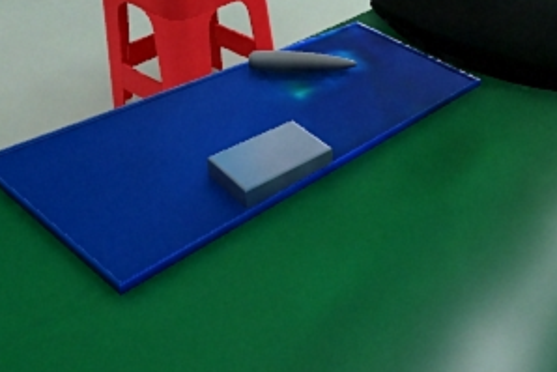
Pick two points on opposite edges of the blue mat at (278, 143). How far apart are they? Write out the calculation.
True size ≈ 31.6 cm
Edges: (44, 228), (470, 74)
Size in pixels = sqrt((470 - 44)^2 + (228 - 74)^2) = 453 px
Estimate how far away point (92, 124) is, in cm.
38.8
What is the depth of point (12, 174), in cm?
34.4
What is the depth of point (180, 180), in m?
0.348
